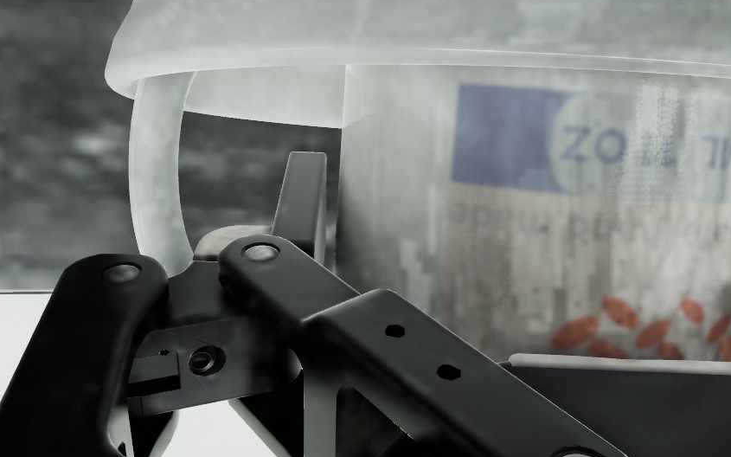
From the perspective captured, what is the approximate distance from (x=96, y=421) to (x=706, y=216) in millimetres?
87

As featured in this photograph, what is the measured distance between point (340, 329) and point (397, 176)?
0.04 metres

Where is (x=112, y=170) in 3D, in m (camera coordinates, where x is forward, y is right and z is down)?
(0.205, -0.065, -0.015)

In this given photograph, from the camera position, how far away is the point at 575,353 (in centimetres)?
11.6

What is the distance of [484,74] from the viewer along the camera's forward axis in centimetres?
11.3

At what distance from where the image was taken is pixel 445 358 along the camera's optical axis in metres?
0.09

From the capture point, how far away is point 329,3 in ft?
0.28

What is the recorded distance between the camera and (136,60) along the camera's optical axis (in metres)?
0.11

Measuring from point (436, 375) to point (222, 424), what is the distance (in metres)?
0.16

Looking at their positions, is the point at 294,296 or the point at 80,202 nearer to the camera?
the point at 294,296

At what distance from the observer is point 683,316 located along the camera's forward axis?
11.7 centimetres

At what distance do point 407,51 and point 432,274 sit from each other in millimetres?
48

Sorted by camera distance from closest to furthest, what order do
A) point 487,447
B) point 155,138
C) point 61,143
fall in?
point 487,447 → point 155,138 → point 61,143

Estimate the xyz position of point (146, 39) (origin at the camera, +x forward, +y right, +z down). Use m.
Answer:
(0.104, -0.029, -0.025)

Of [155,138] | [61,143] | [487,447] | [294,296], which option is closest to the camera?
[487,447]

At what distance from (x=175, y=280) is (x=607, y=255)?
2.48 inches

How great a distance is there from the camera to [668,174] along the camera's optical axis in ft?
0.37

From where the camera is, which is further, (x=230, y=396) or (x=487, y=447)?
(x=230, y=396)

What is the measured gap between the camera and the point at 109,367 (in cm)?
9.1

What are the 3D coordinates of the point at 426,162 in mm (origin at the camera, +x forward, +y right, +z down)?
(121, 9, -10)

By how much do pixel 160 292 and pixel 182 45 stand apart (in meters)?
0.03

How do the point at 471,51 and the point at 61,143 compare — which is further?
the point at 61,143

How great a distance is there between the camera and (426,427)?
8.2 cm
